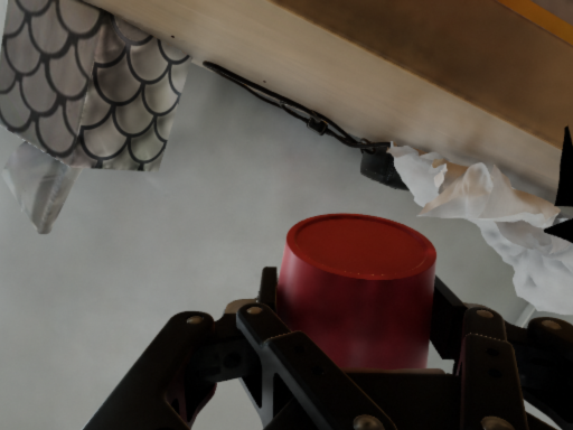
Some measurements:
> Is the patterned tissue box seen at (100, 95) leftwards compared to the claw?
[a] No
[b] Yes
b
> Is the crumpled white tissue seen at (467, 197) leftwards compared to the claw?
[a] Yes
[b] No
b
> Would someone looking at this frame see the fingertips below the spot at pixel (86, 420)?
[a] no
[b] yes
a
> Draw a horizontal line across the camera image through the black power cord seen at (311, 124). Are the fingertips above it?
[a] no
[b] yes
a
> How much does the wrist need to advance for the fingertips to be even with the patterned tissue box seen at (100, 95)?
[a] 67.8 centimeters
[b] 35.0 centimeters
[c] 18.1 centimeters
c
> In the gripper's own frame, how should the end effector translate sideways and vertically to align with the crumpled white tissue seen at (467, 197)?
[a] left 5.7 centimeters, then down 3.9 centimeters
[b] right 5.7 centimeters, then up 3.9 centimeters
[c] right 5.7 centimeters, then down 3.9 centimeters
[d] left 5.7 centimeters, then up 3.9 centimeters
b
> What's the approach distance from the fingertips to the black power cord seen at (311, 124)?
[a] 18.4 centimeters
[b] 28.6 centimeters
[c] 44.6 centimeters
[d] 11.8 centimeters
b
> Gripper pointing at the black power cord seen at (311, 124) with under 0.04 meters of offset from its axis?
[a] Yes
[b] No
b
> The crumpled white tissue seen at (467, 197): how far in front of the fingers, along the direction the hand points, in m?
0.008 meters
